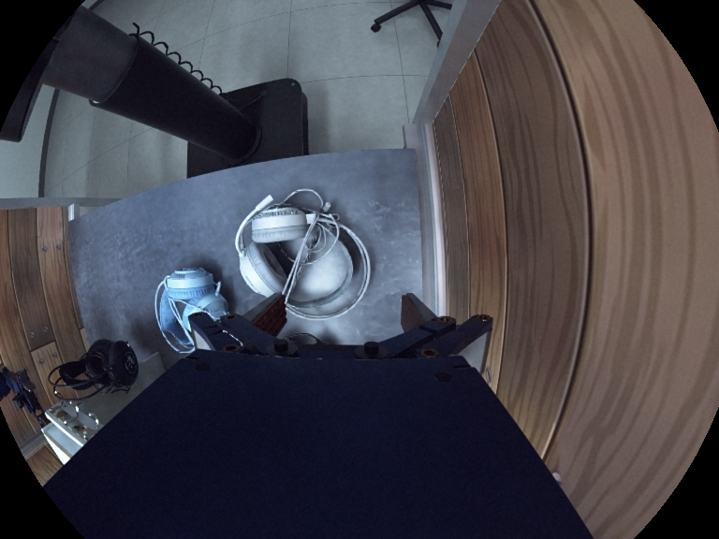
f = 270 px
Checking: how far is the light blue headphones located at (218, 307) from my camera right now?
45.8cm
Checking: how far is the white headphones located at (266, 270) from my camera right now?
40.2cm
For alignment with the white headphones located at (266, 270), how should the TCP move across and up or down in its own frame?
left 13.7cm / down 1.8cm
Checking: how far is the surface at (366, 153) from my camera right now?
45.9cm
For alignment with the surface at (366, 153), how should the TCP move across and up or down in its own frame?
right 2.3cm / up 18.5cm
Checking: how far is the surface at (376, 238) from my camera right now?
48.6cm
